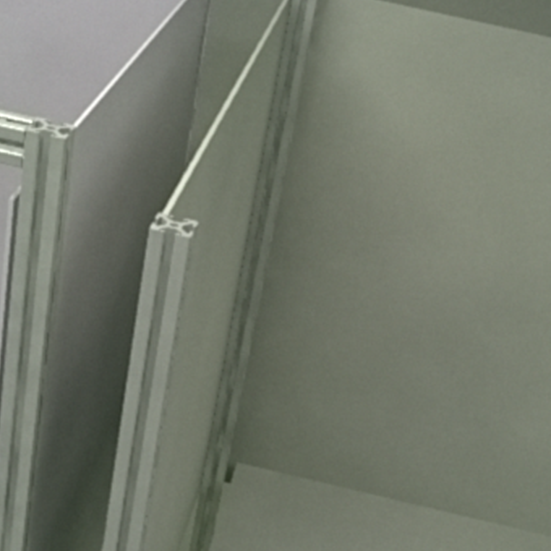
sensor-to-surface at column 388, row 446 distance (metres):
2.67
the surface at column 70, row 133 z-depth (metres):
1.38
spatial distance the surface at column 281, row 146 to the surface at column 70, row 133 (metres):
1.05
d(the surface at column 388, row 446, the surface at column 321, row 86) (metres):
0.71
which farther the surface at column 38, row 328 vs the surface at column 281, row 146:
surface at column 281, row 146
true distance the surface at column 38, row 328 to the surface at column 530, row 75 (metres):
1.17
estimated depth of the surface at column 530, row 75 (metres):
2.34
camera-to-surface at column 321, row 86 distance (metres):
2.40
